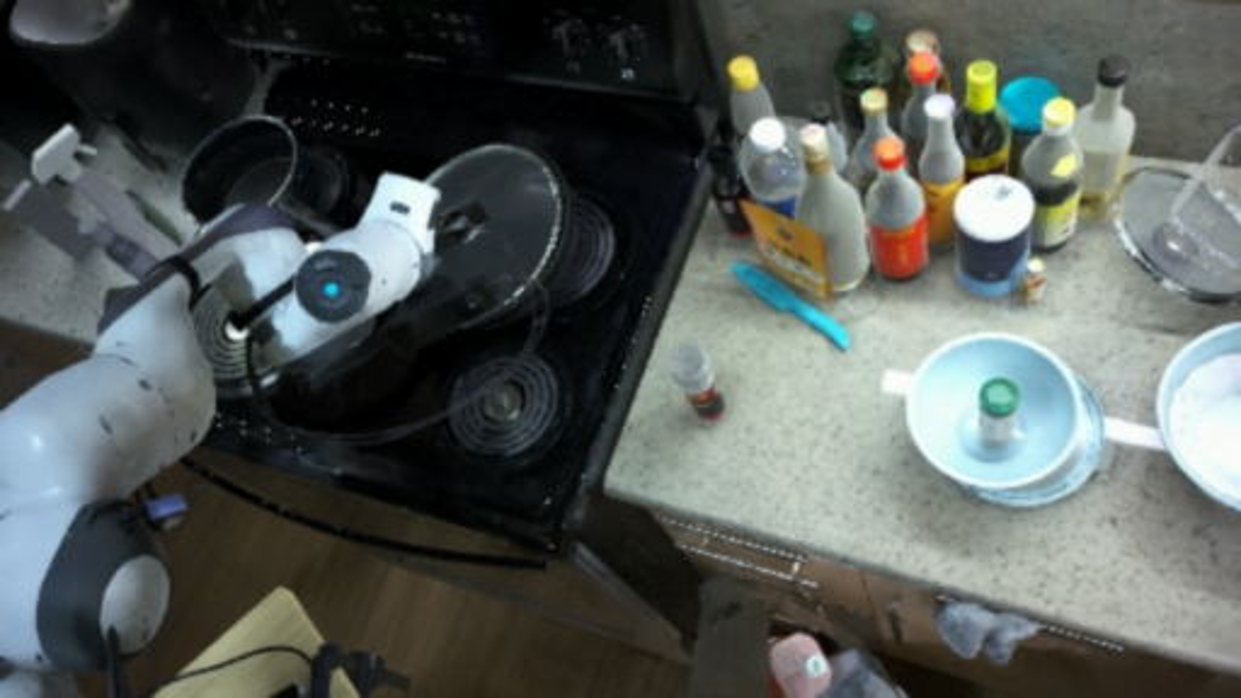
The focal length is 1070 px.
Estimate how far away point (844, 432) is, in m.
1.30
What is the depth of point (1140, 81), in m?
1.24
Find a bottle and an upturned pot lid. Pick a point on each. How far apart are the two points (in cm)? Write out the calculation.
Bottle: at (888, 245), depth ≈ 128.6 cm
Upturned pot lid: at (1133, 199), depth ≈ 126.8 cm
Difference in the image plane ≈ 28.9 cm
Depth difference = 128.6 - 126.8 = 1.8 cm
Total distance = √(difference in the image plane² + depth difference²) = √(28.9² + 1.8²) = 29.0 cm
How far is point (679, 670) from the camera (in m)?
2.08
